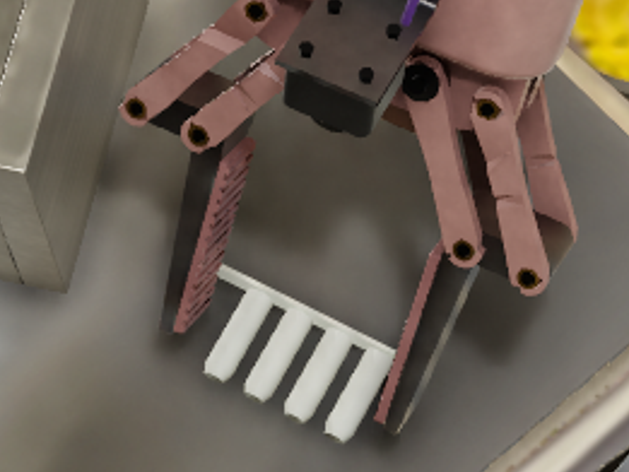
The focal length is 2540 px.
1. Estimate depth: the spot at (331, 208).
29.5in
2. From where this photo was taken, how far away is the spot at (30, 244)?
27.8in
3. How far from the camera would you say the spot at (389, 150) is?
29.8in
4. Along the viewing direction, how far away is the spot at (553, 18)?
24.7in
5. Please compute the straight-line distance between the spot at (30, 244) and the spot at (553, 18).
6.6in
